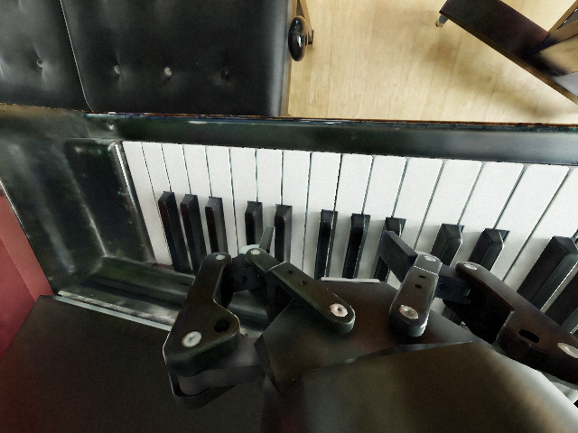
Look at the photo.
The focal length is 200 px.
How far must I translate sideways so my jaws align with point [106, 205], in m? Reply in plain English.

In the left-right direction, point [106, 205] is displaced from the claw by 0.238 m left.

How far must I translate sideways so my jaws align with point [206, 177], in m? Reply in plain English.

In the left-right direction, point [206, 177] is displaced from the claw by 0.110 m left.

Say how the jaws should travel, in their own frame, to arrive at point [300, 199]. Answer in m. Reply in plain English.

The fingertips will meet point [300, 199] after a gripper-frame move of 0.021 m left, 0.026 m up and 0.014 m forward.

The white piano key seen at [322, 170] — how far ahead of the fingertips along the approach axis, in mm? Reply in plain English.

The forward offset of the white piano key seen at [322, 170] from the gripper's fingertips along the approach axis is 9 mm.

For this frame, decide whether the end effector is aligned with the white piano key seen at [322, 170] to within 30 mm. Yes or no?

No.

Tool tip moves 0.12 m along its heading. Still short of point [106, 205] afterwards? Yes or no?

No.

